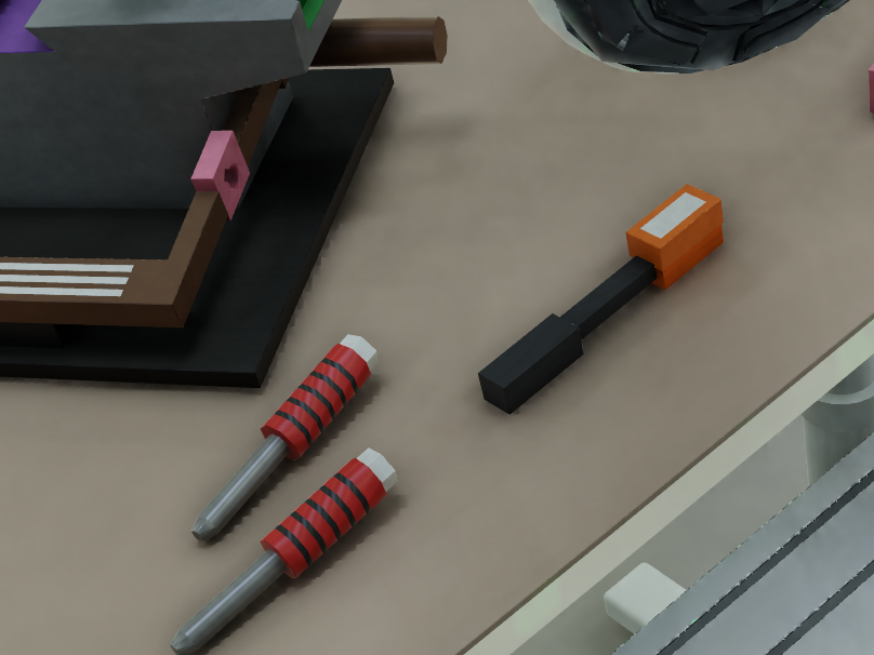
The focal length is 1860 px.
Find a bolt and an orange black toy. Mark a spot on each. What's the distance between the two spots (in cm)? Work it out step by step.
Bolt: at (357, 477), depth ≈ 55.7 cm
Orange black toy: at (684, 248), depth ≈ 60.7 cm
Offset in the image plane ≈ 12.9 cm
Depth offset = 60.7 - 55.7 = 5.0 cm
Total distance = √(offset in the image plane² + depth offset²) = √(12.9² + 5.0²) = 13.8 cm
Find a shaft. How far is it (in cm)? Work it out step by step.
Position in the image: (409, 34)
Edge pixels: (377, 17), (378, 64)
Size in the image = √((378 - 377)² + (64 - 17)²) = 47 px
Actual size ≈ 1.7 cm
Depth = focal length × actual size / size in the image = 1860 × 1.7 / 47 = 67.3 cm
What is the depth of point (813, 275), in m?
0.60
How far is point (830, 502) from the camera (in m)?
0.73
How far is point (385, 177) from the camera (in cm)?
69.0
